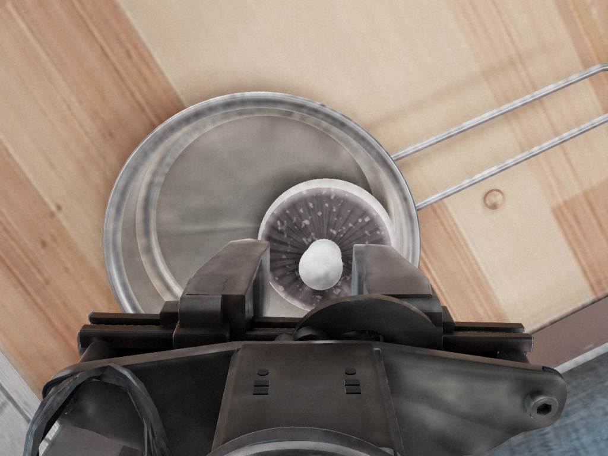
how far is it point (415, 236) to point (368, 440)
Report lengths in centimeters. Roughly 11.9 centimetres in a straight line.
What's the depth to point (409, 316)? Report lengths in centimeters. Depth: 13.8 centimetres.
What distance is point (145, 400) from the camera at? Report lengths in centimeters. 10.4 centimetres.
